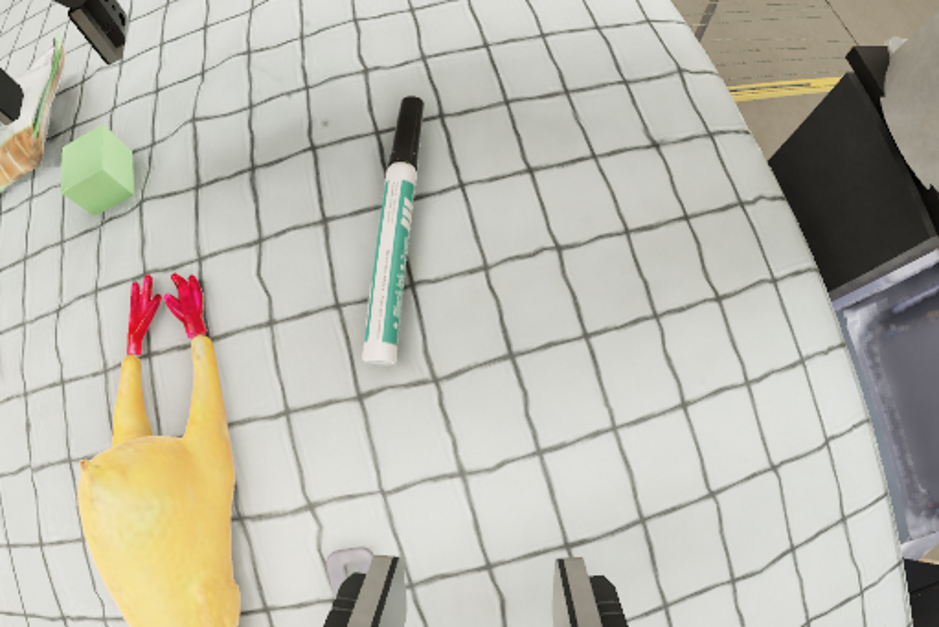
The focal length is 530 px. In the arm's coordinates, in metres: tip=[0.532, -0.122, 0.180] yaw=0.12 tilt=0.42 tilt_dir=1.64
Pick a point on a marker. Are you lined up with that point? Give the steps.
Marker: at (394, 265)
Spot straight below the gripper: (480, 527)
Offset right in the image ≈ -0.042 m
Offset up in the image ≈ 0.123 m
Image right, in the arm's axes = (cos(yaw), sin(yaw)) = (cos(0.12), sin(0.12)) = (0.993, 0.120)
Image up, in the arm's axes = (-sin(yaw), cos(yaw)) = (-0.120, 0.993)
Move = offset right · image right + offset up · image up = -0.042 · (0.993, 0.120) + 0.123 · (-0.120, 0.993) = (-0.056, 0.117) m
Target = tip + move = (0.532, -0.122) + (-0.056, 0.117) = (0.476, -0.005) m
Distance to move = √((-0.056)² + 0.117²) = 0.130 m
Lined up (within 0.02 m)? 0.130 ≥ 0.02, so no
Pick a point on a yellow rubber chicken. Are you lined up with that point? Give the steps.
Yellow rubber chicken: at (171, 554)
Spot straight below the gripper: (480, 527)
Offset right in the image ≈ -0.132 m
Offset up in the image ≈ -0.015 m
Image right, in the arm's axes = (cos(yaw), sin(yaw)) = (cos(0.12), sin(0.12)) = (0.993, 0.120)
Image up, in the arm's axes = (-sin(yaw), cos(yaw)) = (-0.120, 0.993)
Move = offset right · image right + offset up · image up = -0.132 · (0.993, 0.120) + (-0.015) · (-0.120, 0.993) = (-0.129, -0.031) m
Target = tip + move = (0.532, -0.122) + (-0.129, -0.031) = (0.403, -0.153) m
Distance to move = √((-0.129)² + (-0.031)²) = 0.133 m
Lined up (within 0.02 m)? 0.133 ≥ 0.02, so no
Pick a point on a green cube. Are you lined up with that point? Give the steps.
Green cube: at (103, 168)
Spot straight below the gripper: (480, 527)
Offset right in the image ≈ -0.219 m
Offset up in the image ≈ 0.180 m
Image right, in the arm's axes = (cos(yaw), sin(yaw)) = (cos(0.12), sin(0.12)) = (0.993, 0.120)
Image up, in the arm's axes = (-sin(yaw), cos(yaw)) = (-0.120, 0.993)
Move = offset right · image right + offset up · image up = -0.219 · (0.993, 0.120) + 0.180 · (-0.120, 0.993) = (-0.239, 0.152) m
Target = tip + move = (0.532, -0.122) + (-0.239, 0.152) = (0.293, 0.030) m
Distance to move = √((-0.239)² + 0.152²) = 0.283 m
Lined up (within 0.02 m)? 0.283 ≥ 0.02, so no
